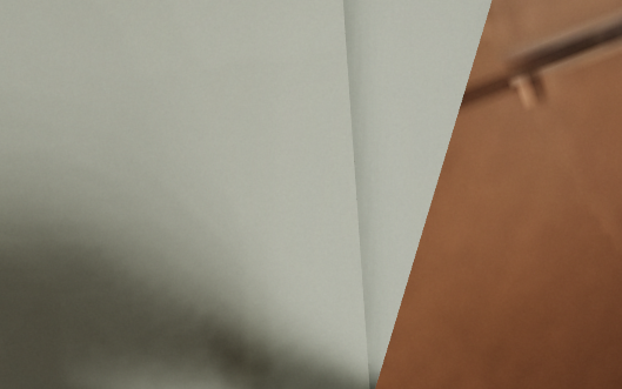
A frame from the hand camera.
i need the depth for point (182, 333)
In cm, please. 10.3 cm
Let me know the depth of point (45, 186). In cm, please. 9.4 cm
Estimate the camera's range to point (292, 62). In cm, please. 8.9 cm
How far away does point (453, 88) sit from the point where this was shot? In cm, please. 9.4 cm
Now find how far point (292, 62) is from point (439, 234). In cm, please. 8.5 cm
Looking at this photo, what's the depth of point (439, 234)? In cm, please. 16.7 cm
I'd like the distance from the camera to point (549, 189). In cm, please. 16.4 cm
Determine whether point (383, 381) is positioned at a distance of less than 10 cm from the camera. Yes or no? No
